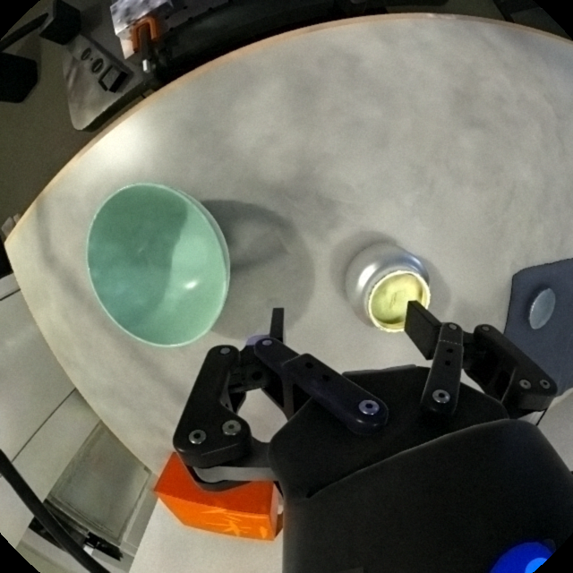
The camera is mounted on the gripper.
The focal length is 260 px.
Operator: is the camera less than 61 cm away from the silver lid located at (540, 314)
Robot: Yes
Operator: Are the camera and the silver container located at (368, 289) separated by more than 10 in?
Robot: No
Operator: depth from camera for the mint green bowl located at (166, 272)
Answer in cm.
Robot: 27.3 cm
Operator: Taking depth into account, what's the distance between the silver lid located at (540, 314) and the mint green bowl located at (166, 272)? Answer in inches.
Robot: 19.7 in
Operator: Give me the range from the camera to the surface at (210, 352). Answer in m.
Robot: 0.107 m
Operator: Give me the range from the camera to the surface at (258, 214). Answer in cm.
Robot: 25.1 cm
